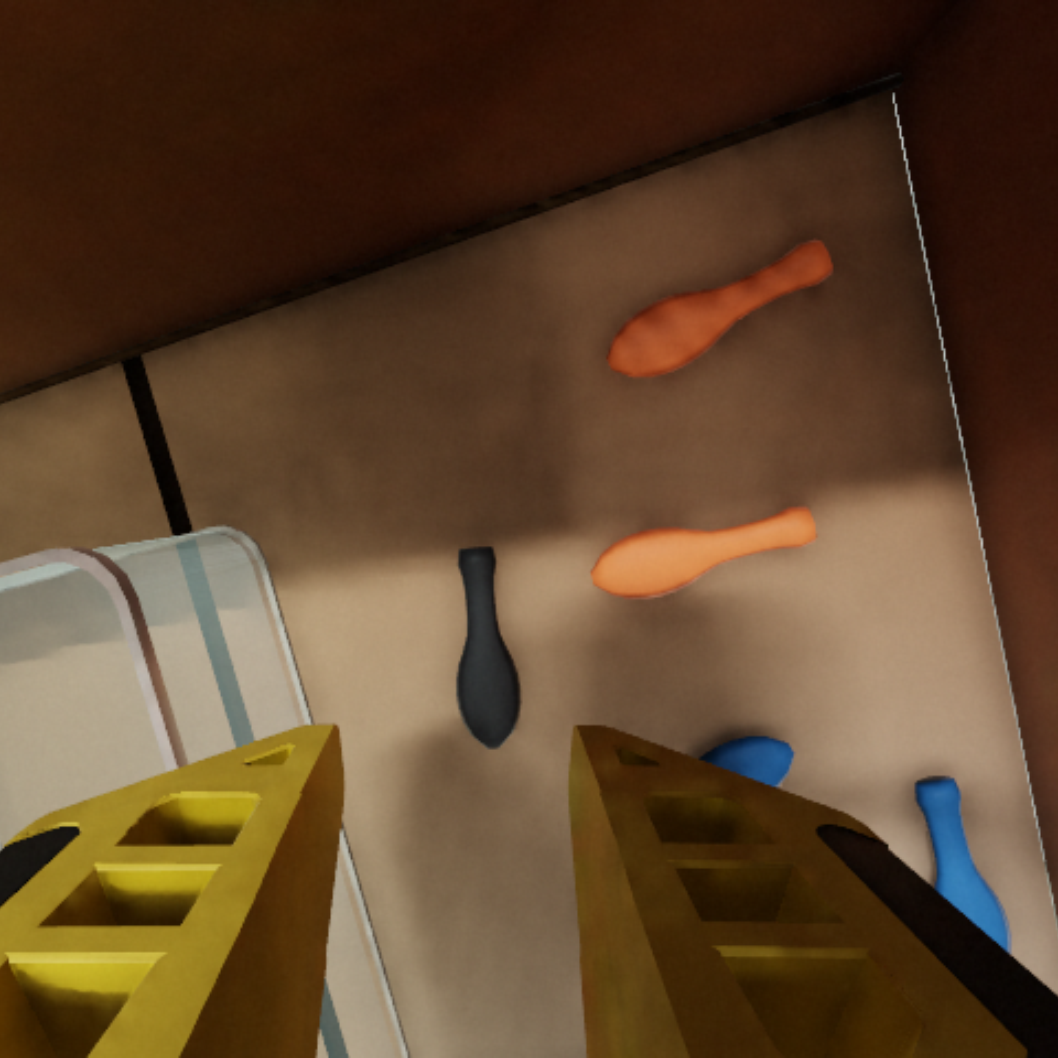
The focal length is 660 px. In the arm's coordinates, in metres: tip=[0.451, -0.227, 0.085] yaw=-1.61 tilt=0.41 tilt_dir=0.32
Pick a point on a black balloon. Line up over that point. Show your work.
Black balloon: at (477, 679)
Going straight down, the gripper lands at: (503, 632)
Error right in the image ~ -0.006 m
Error up in the image ~ -0.010 m
Image right, in the arm's axes = (cos(yaw), sin(yaw)) = (cos(-1.61), sin(-1.61)) = (-0.039, -0.999)
Image up, in the arm's axes = (-sin(yaw), cos(yaw)) = (0.999, -0.039)
Move = error right * image right + error up * image up = -0.006 * (-0.039, -0.999) + (-0.010) * (0.999, -0.039) = (-0.010, 0.006) m
New position = tip + move = (0.451, -0.227) + (-0.010, 0.006) = (0.441, -0.221) m
Length of the move = sqrt((-0.010)**2 + 0.006**2) = 0.012 m
Lined up before moving (within 0.02 m)? 0.012 < 0.02, so yes
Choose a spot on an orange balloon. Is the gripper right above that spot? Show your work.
Orange balloon: at (662, 329)
Going straight down, the gripper lands at: (503, 632)
Error right in the image ~ 0.034 m
Error up in the image ~ 0.068 m
Image right, in the arm's axes = (cos(yaw), sin(yaw)) = (cos(-1.61), sin(-1.61)) = (-0.039, -0.999)
Image up, in the arm's axes = (-sin(yaw), cos(yaw)) = (0.999, -0.039)
Move = error right * image right + error up * image up = 0.034 * (-0.039, -0.999) + 0.068 * (0.999, -0.039) = (0.067, -0.037) m
New position = tip + move = (0.451, -0.227) + (0.067, -0.037) = (0.518, -0.264) m
Length of the move = sqrt(0.067**2 + (-0.037)**2) = 0.077 m
Lined up (within 0.02 m)? 0.077 >= 0.02, so no
